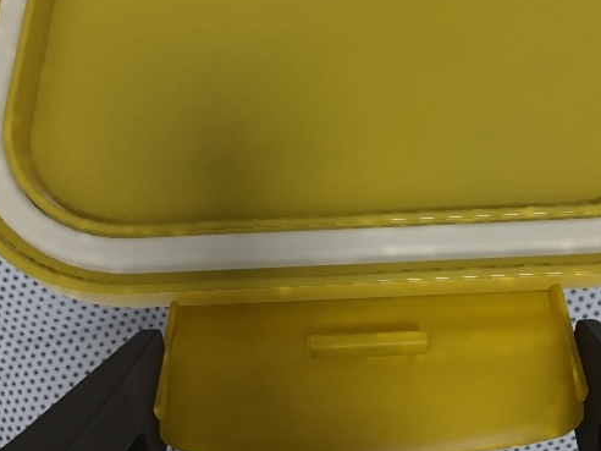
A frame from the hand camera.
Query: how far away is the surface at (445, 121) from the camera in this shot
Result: ~12.8 cm
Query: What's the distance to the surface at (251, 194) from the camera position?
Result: ~12.6 cm
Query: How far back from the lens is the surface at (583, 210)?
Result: ~11.2 cm
